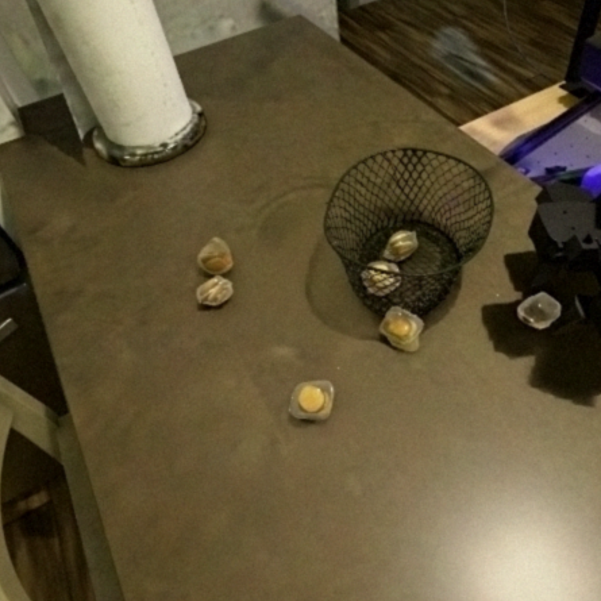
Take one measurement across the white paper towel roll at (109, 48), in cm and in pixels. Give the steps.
Real size ≈ 17.2 cm
Opposite edges: (54, 70), (161, 29)
Size in pixels = √((161 − 54)² + (70 − 29)²) = 115 px
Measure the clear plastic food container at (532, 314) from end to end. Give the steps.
Real size ≈ 4.0 cm
Opposite edges: (526, 324), (552, 297)
Size in pixels = √((552 − 526)² + (324 − 297)²) = 37 px
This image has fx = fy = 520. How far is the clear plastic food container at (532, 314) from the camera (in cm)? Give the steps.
Distance from the camera = focal length × real size ÷ size in pixels = 520 × 4.0 ÷ 37 = 56.2 cm
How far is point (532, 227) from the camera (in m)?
0.48
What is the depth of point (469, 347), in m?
0.56
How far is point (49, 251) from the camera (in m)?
0.70
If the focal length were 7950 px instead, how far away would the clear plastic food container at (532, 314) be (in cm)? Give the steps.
Distance from the camera = focal length × real size ÷ size in pixels = 7950 × 4.0 ÷ 37 = 859.5 cm
